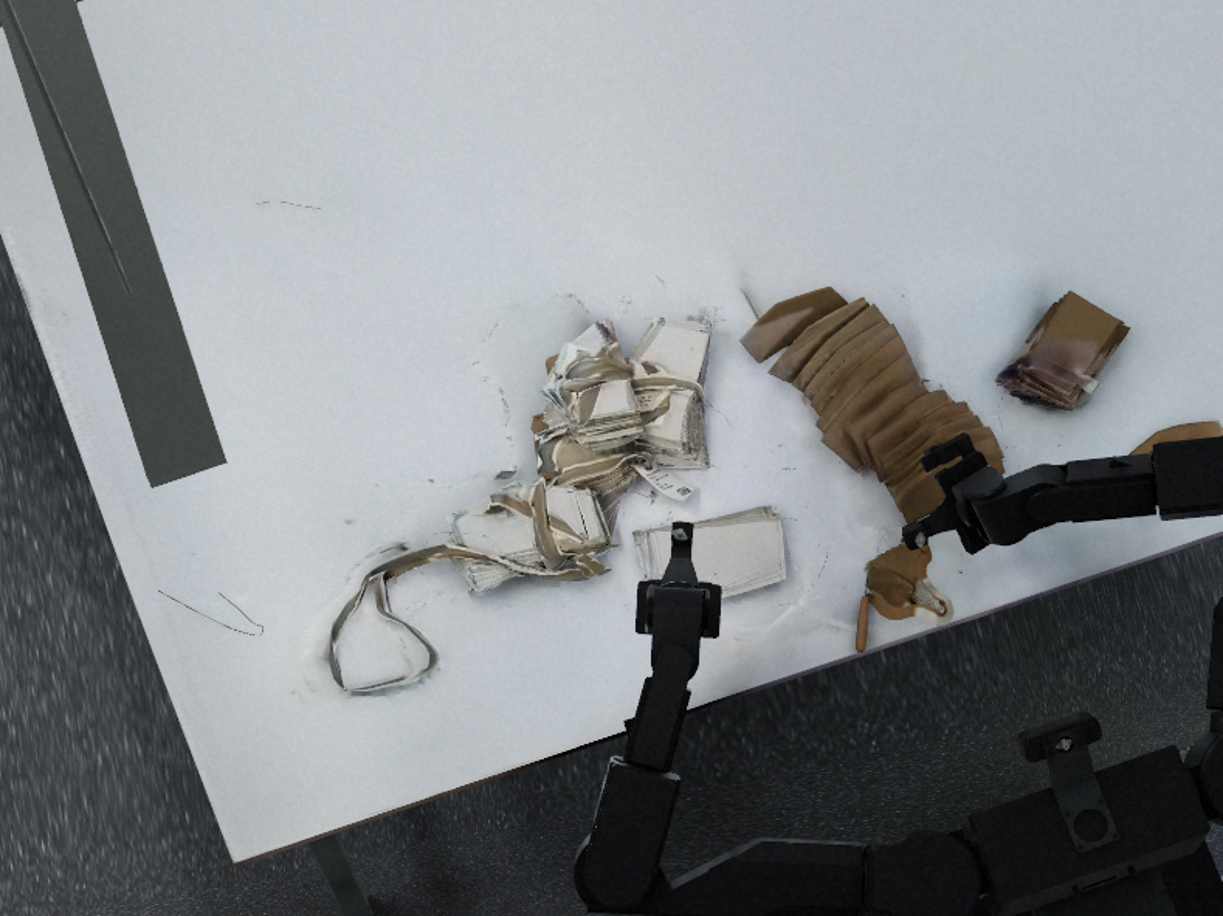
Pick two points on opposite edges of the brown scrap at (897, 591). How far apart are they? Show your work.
Real size ≈ 8.0 cm
Edges: (870, 602), (928, 579)
Size in the image = √((928 - 870)² + (602 - 579)²) = 62 px
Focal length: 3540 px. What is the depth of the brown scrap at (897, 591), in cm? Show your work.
Distance from the camera = focal length · real size / size in the image = 3540 · 8.0 / 62 = 456.8 cm
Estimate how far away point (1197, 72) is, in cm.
467.9
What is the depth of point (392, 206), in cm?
469.9
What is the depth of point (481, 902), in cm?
529.1
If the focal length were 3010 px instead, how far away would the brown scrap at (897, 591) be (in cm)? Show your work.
Distance from the camera = focal length · real size / size in the image = 3010 · 8.0 / 62 = 388.4 cm
